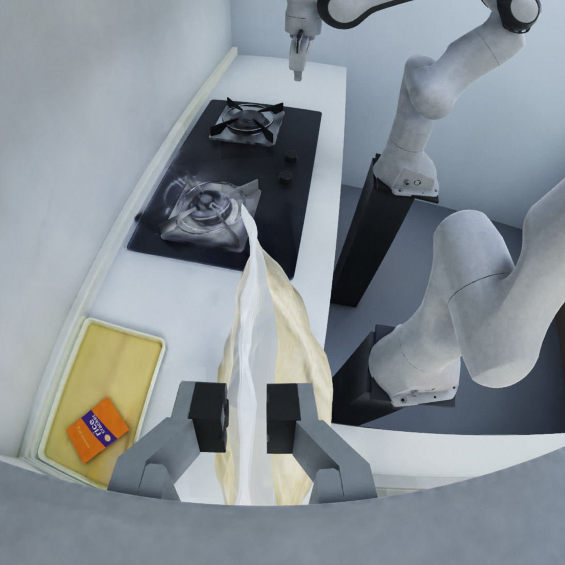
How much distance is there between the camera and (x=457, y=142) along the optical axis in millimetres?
1621

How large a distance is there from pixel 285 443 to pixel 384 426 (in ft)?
4.867

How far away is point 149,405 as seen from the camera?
62.1 centimetres

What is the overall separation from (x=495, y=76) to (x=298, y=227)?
1.387 metres

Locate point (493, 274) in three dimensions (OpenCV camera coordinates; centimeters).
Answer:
(26.1, -0.8, 36.1)

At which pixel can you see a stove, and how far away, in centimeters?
(165, 227), 79.9 centimeters

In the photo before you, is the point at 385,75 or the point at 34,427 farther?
the point at 385,75

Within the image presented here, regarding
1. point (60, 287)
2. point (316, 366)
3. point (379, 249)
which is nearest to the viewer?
point (316, 366)

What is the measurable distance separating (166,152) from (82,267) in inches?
18.09

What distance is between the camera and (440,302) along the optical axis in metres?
0.458

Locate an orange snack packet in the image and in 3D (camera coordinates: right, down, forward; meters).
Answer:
[87, 432], at (-0.388, 0.307, 0.554)

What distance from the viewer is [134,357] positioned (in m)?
0.657

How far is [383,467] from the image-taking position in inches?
23.15

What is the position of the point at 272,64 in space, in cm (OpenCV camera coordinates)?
(-3.6, -103.1, 136.4)

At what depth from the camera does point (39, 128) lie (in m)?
0.445

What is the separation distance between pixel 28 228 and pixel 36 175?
9.8 centimetres

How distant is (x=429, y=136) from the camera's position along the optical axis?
163.7cm

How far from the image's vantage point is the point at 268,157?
987mm

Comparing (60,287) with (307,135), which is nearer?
(60,287)
